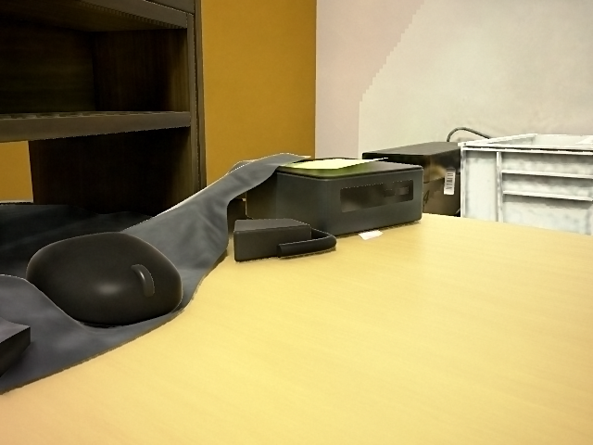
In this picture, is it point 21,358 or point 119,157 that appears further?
point 119,157

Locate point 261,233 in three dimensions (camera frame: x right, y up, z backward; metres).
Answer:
(-0.023, -0.007, -0.387)

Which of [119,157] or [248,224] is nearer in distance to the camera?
[248,224]

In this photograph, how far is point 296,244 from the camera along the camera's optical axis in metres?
0.40

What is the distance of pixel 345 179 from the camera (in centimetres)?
44.6

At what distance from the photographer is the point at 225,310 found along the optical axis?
11.74 inches

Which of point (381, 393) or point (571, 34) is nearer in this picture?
point (381, 393)

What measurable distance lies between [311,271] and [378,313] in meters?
0.08

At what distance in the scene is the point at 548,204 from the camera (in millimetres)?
1045

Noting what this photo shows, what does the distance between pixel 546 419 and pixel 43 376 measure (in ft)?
0.60

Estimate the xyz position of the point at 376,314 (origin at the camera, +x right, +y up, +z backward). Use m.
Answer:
(0.040, -0.046, -0.291)

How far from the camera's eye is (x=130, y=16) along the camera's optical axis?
41.5 centimetres

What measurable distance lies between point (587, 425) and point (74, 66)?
0.46 m

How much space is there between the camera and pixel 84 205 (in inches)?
21.53

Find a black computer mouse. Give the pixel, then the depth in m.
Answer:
[96,275], 0.274 m

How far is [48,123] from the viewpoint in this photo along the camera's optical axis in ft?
1.09

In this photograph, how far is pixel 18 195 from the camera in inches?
50.72

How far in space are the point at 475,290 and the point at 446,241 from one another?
0.12 meters
